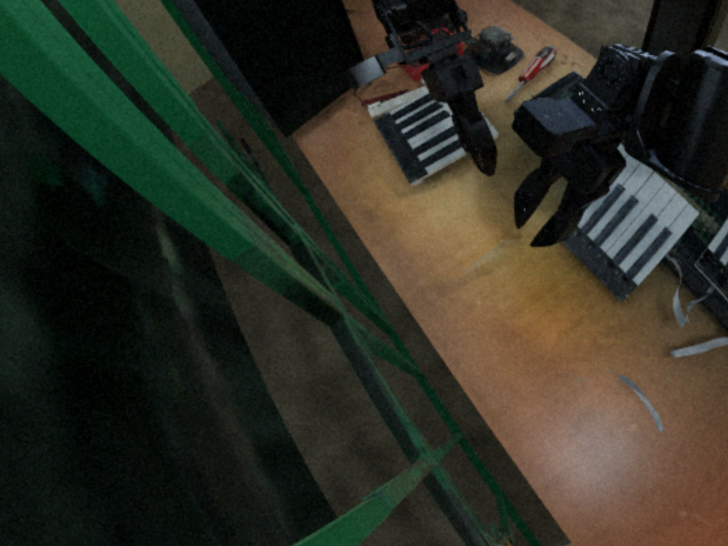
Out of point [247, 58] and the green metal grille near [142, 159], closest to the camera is the green metal grille near [142, 159].
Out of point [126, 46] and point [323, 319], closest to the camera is point [126, 46].
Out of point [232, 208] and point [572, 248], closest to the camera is point [232, 208].
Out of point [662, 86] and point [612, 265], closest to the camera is point [662, 86].
